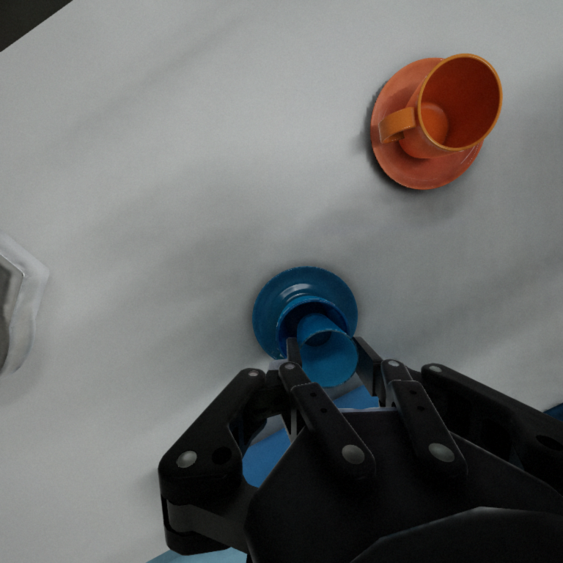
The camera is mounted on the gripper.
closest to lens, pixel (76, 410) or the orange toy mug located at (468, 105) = The orange toy mug located at (468, 105).
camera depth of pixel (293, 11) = 7.2 inches.
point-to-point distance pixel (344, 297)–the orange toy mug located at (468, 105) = 6.9 inches.
